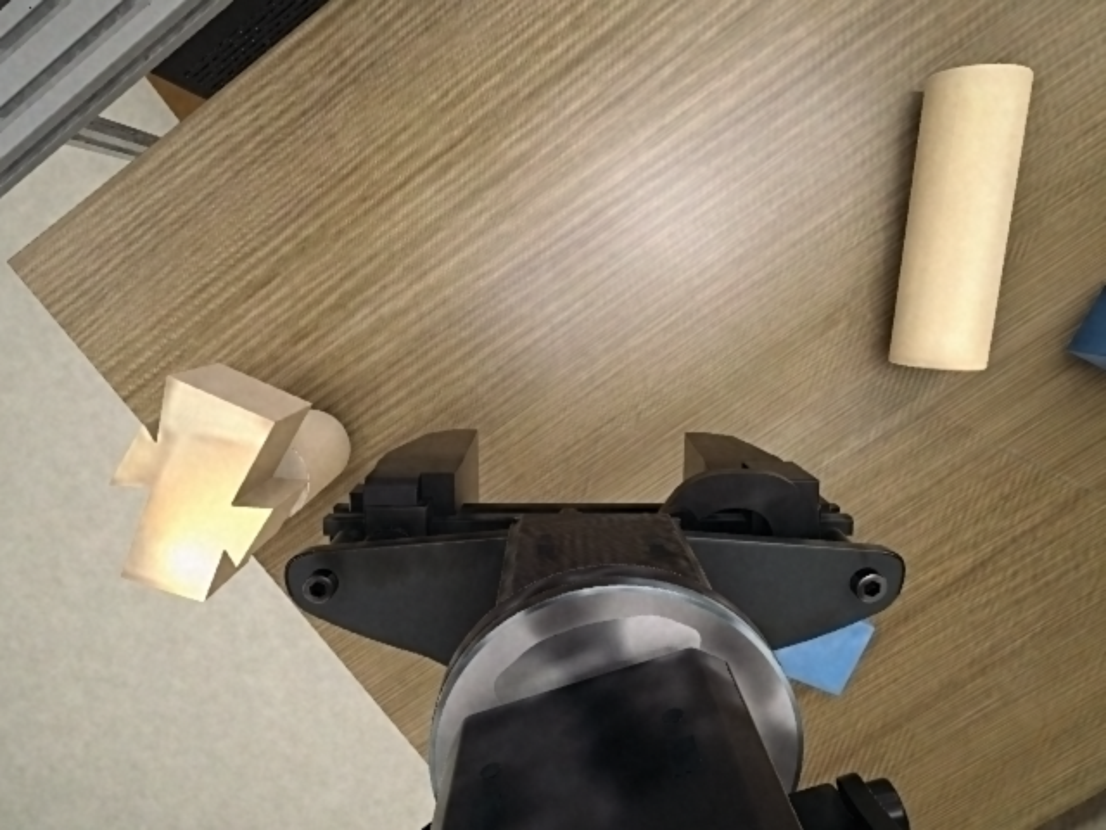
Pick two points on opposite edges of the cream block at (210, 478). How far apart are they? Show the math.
Actual size ≈ 6.6 cm
Endpoints: (152, 586), (263, 382)
Size in the image = √((263 − 152)² + (586 − 382)²) = 232 px
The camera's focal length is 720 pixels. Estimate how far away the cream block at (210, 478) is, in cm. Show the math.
Depth = focal length × actual size / size in the image = 720 × 6.6 / 232 = 20.5 cm
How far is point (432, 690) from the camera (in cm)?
29.8
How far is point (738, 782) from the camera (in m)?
0.052
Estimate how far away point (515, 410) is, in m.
0.274
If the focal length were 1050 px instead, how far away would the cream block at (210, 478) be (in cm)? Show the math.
Depth = focal length × actual size / size in the image = 1050 × 6.6 / 232 = 29.9 cm
